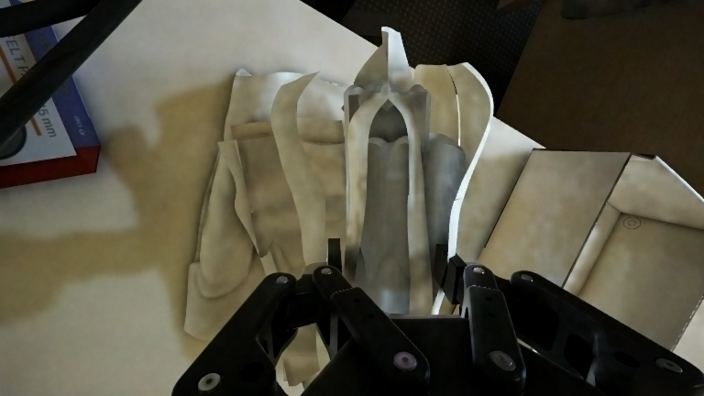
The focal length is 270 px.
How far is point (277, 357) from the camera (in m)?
0.103
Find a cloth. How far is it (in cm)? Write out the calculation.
Pixel: (421, 188)
Opposite edges: (345, 159), (465, 192)
Size in the image = √((465 − 345)² + (192 − 159)²) = 124 px
True size ≈ 6.6 cm
Distance = focal length × true size / size in the image = 270 × 6.6 / 124 = 14.4 cm
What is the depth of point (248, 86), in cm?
25.0
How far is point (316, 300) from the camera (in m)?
0.115
